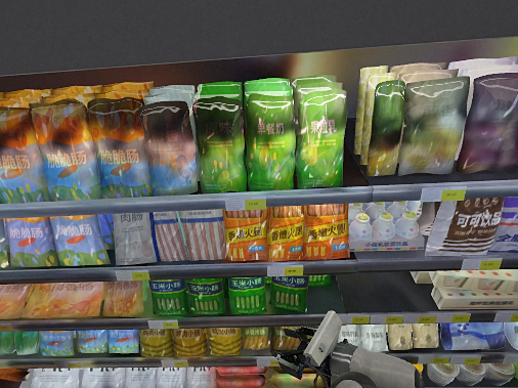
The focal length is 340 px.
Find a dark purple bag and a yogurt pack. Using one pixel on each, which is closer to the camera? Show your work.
Dark purple bag: pixel (488, 139), depth ~ 72.4 cm
Yogurt pack: pixel (466, 297), depth ~ 96.7 cm
Depths: 72.4 < 96.7
Closer: dark purple bag
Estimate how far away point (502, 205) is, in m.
0.781
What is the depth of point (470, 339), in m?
1.101
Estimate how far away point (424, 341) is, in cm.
111.8
